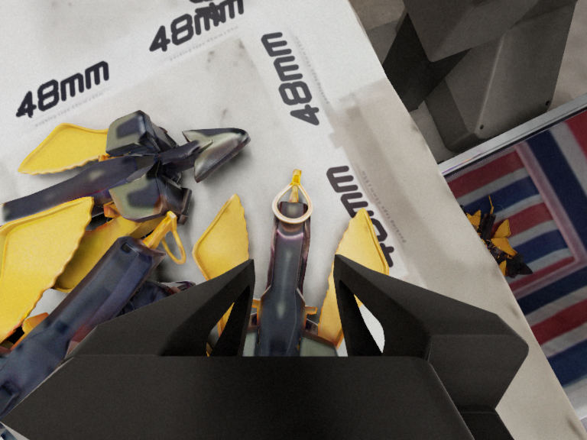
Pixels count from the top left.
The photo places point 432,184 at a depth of 8.1 in.
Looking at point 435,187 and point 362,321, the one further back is point 435,187.
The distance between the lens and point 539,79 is 21.5 in.
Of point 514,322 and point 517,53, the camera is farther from point 517,53.
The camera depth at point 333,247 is 8.1 in.
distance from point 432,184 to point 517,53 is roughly 23.8 in
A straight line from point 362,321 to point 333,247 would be 4.4 in long.
